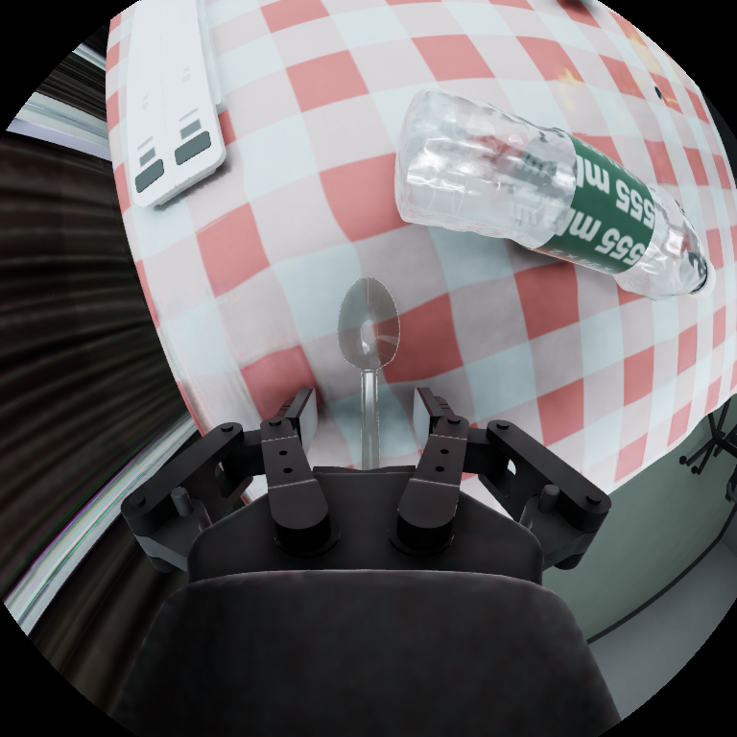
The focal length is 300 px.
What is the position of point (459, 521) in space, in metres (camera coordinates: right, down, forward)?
(0.021, 0.036, 0.062)

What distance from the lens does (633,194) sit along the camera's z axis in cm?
7.3

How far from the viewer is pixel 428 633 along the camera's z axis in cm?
1.8

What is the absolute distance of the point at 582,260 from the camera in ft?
0.340

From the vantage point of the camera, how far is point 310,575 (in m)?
0.025

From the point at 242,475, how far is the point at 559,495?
0.359 ft

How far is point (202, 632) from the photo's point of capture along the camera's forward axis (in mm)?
18

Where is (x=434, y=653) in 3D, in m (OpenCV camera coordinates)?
(0.005, 0.023, 0.016)

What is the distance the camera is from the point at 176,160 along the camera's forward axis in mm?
104

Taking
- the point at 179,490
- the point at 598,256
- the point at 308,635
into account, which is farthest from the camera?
the point at 598,256

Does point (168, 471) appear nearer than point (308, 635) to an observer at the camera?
No

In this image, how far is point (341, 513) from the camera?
0.066 metres

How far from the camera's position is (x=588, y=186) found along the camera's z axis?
7.3cm

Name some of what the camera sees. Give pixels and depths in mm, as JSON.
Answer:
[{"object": "transparent spoon", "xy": [373, 305], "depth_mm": 145}, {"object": "clear plastic bottle", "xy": [453, 144], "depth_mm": 73}, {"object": "long flat white bar", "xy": [167, 123], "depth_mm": 97}]

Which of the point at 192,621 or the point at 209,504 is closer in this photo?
the point at 192,621

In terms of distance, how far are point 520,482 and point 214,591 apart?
9.1cm

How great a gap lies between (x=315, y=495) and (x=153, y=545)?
0.052 m

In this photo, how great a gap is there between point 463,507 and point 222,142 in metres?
0.180
